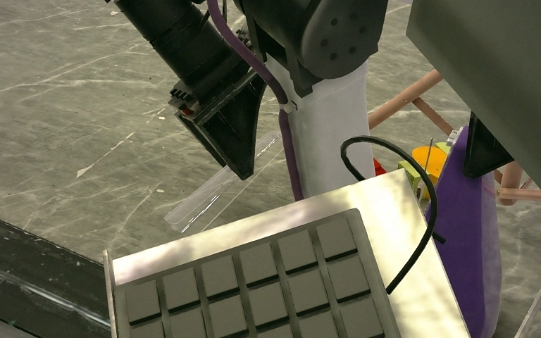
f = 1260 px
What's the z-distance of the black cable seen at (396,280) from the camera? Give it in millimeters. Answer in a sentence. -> The range from the camera to the black cable seen at (396,280) is 616 millimetres.
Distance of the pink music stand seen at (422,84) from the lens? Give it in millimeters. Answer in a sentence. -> The camera's distance to the pink music stand seen at (422,84) comes out to 1252 millimetres.
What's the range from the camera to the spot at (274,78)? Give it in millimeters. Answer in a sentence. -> The distance from the camera to the spot at (274,78) is 854 millimetres.
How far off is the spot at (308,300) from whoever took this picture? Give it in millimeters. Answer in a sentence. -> Along the camera's viewing axis, the spot at (308,300) is 621 millimetres out.
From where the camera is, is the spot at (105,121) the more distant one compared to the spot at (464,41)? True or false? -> true
